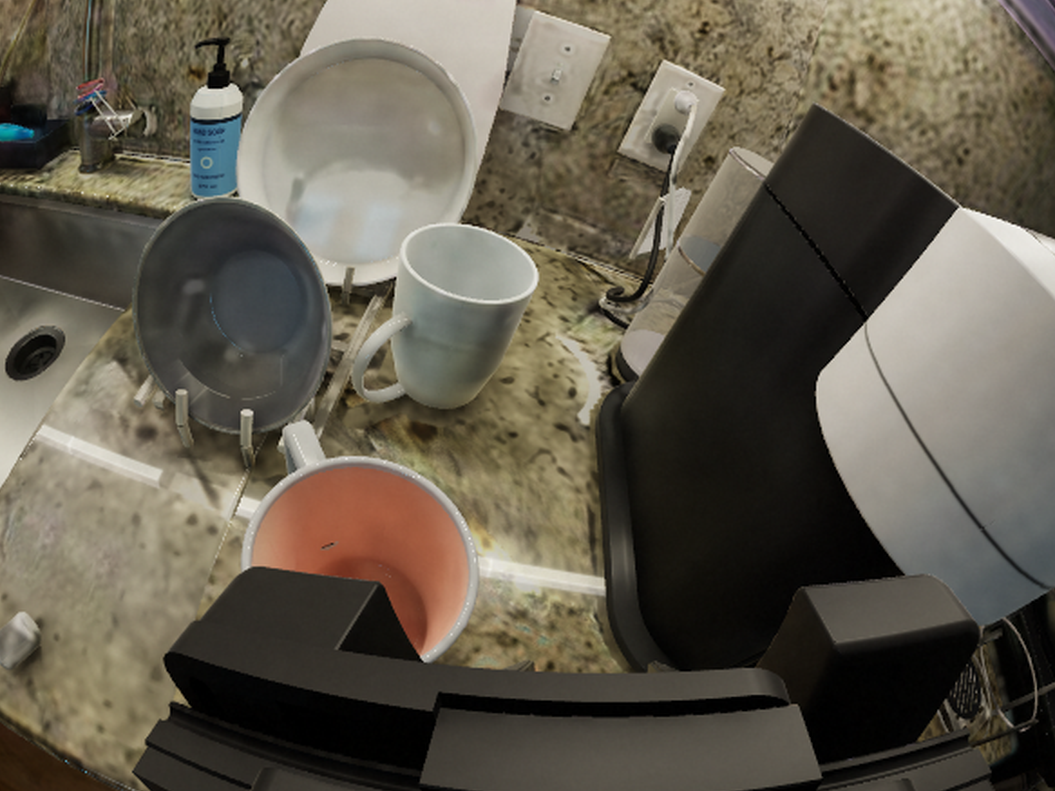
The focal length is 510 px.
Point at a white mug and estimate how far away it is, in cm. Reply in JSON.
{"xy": [440, 317], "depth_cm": 29.3}
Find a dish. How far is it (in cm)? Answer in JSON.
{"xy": [254, 292], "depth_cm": 27.3}
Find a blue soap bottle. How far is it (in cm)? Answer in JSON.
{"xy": [216, 125], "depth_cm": 35.9}
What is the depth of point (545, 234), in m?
0.578
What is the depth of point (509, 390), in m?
0.413
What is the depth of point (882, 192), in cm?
17.6
